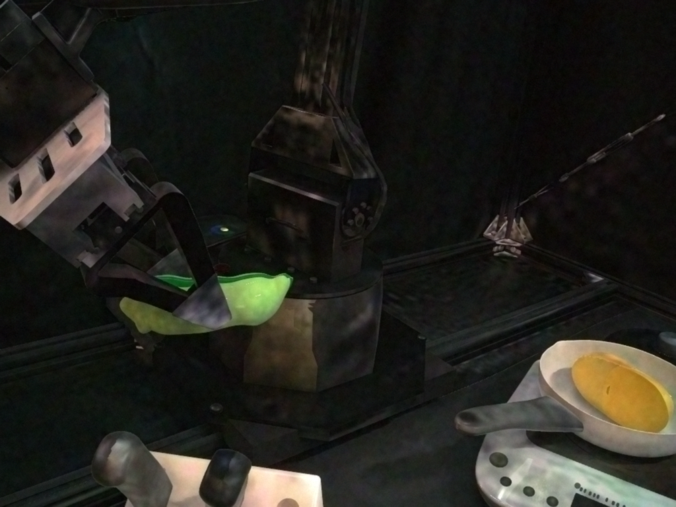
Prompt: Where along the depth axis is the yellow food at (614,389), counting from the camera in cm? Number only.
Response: 46.3

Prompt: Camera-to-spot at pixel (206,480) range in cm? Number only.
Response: 19.3

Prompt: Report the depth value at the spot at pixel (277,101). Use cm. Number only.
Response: 64.4

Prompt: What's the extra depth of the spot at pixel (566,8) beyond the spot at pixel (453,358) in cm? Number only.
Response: 17.8

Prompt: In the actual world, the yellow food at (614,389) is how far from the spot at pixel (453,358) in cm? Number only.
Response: 16.0

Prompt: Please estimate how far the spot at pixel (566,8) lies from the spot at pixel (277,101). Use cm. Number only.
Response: 37.8

